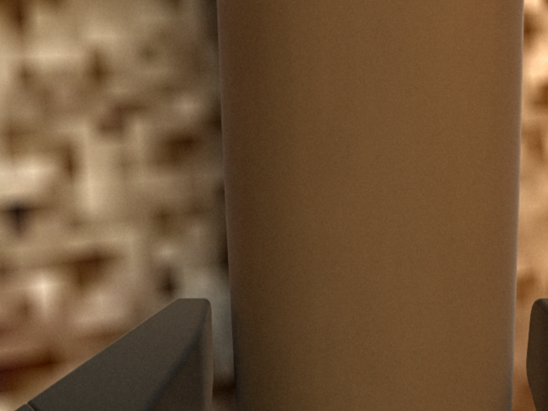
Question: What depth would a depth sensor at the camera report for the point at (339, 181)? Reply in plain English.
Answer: Depth: 90 millimeters.

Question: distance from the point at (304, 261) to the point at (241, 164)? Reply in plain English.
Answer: Straight line: 13 millimeters.

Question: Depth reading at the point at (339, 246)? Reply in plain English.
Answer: The camera is 91 millimeters from the point at (339, 246).

